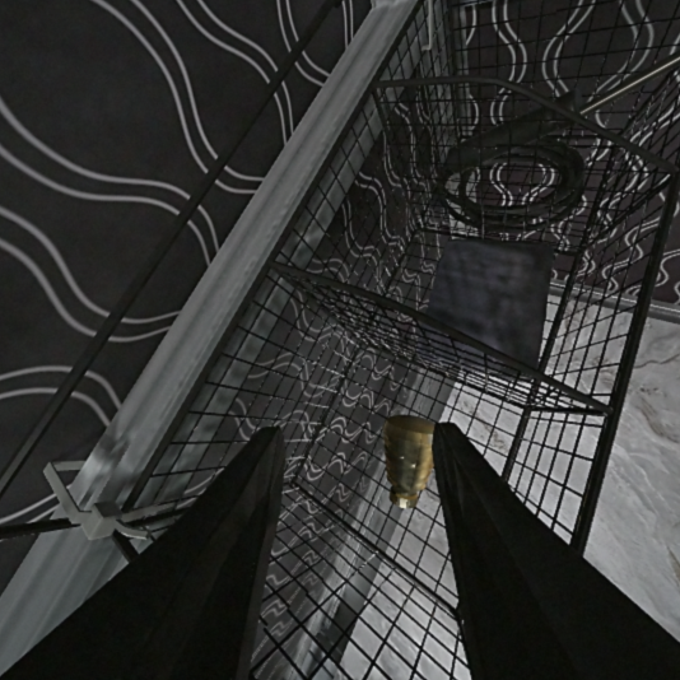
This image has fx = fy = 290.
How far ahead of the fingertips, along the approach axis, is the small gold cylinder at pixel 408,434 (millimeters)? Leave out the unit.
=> 42
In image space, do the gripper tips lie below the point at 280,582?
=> no
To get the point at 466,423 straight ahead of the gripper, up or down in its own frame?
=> down
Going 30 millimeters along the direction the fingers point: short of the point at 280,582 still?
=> yes
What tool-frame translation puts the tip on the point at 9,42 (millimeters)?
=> 93 to the left, 109 up and 49 forward
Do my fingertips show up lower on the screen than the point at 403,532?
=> no
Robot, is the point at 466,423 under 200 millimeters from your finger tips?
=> no
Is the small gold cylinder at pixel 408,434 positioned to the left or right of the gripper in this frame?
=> right
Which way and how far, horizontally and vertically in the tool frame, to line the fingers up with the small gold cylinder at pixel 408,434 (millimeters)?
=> 26 to the right and 53 down
